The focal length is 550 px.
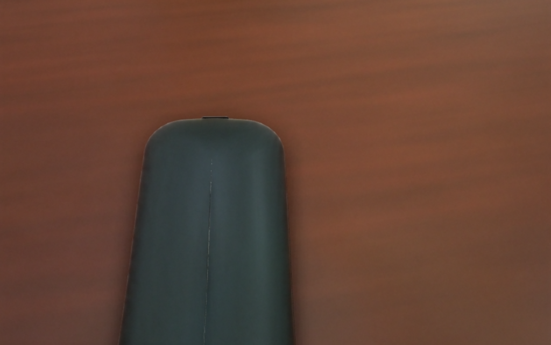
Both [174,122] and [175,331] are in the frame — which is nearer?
[175,331]

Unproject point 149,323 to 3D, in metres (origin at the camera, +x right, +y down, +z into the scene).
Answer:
(-0.028, 0.034, 0.123)

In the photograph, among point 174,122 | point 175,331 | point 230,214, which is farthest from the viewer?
point 174,122

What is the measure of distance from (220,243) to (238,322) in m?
0.02

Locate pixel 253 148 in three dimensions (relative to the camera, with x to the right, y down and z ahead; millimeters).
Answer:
(-6, -7, 155)

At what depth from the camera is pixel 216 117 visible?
0.555 feet

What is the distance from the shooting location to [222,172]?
0.15 metres

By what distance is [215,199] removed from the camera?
0.14 meters

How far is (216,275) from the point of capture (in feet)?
0.43

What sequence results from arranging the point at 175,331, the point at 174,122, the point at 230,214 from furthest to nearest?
the point at 174,122
the point at 230,214
the point at 175,331

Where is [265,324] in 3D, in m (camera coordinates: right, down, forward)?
(-0.002, 0.034, 0.124)

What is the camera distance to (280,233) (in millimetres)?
144

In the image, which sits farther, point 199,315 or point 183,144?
point 183,144

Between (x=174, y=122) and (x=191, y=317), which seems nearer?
(x=191, y=317)

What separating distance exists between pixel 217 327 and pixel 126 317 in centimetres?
2.3

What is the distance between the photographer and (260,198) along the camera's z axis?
0.15 m

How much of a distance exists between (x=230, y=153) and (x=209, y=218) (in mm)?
22

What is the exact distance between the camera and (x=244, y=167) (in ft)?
0.49

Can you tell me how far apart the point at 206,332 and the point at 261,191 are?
42mm

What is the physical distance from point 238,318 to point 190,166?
0.149 feet

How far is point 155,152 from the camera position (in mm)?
155

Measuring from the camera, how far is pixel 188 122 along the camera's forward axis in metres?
0.16
